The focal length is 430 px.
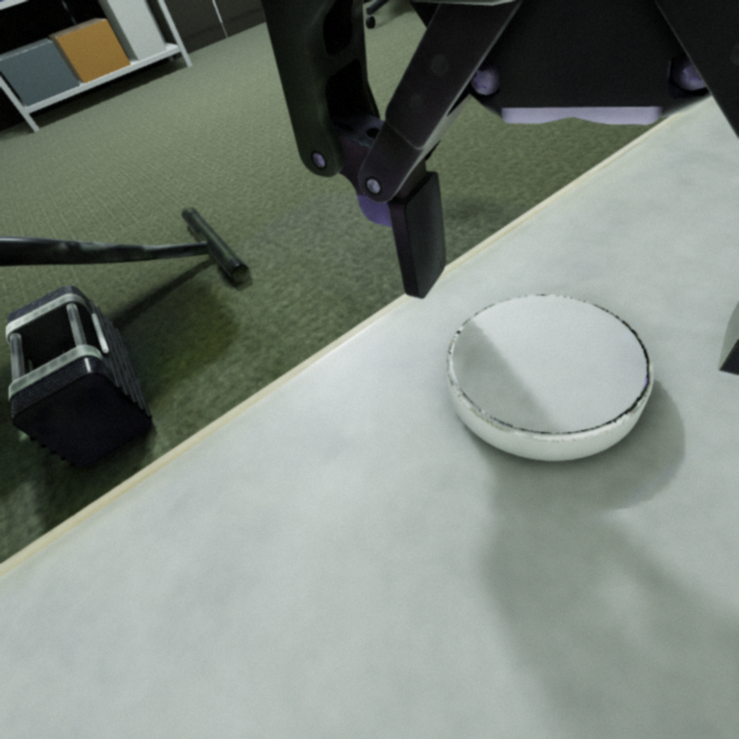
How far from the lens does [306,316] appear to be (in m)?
0.90

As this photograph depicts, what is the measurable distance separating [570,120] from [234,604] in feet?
4.80

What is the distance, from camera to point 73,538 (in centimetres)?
15.0

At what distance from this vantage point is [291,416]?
164 mm

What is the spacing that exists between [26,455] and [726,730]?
3.374 feet

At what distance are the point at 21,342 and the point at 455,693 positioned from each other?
0.98 meters

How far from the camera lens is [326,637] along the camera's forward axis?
114 millimetres

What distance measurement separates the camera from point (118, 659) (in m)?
0.12

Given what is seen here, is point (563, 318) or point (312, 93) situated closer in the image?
point (312, 93)

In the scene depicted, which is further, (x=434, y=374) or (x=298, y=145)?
(x=434, y=374)

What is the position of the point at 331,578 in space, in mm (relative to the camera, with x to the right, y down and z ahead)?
(-11, 60, 123)

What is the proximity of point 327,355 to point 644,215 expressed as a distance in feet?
0.52

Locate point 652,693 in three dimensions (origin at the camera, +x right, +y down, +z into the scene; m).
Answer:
(0.062, 0.071, 0.093)

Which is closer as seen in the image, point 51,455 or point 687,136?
point 687,136

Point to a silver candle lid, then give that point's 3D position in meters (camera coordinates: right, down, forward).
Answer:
(558, 372), at (0.060, 0.001, 0.135)

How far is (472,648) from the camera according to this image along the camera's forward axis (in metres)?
0.10

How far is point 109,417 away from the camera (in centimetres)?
72.7

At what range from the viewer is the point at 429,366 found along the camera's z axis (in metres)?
0.17
